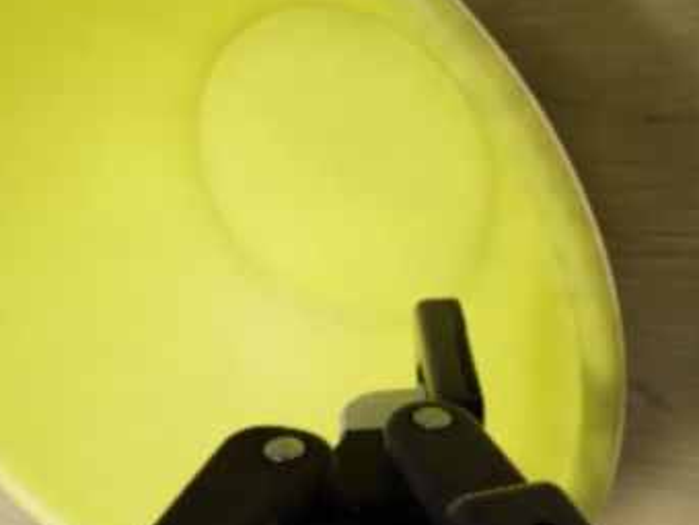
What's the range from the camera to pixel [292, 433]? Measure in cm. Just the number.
12.1
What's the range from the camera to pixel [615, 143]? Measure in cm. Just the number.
20.9
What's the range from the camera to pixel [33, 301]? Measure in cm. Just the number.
24.8
